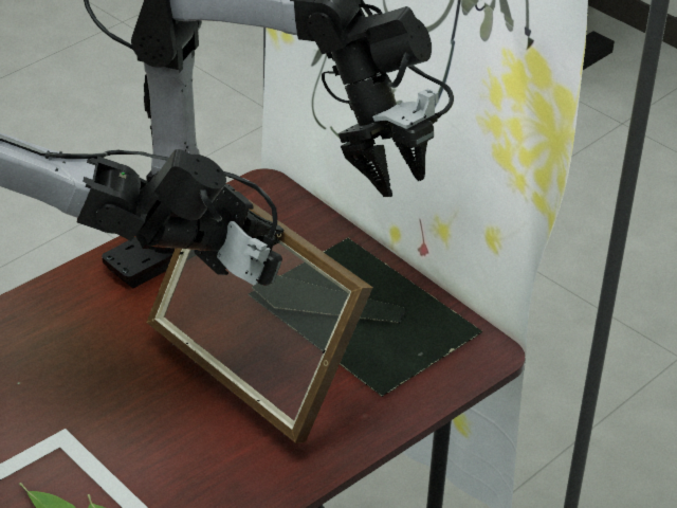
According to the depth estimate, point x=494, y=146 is 2.28 m from the camera.
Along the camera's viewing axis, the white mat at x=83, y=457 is 2.18 m out.
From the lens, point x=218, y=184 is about 2.01 m away.
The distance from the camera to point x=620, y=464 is 3.23 m.
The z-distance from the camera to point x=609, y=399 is 3.36 m.
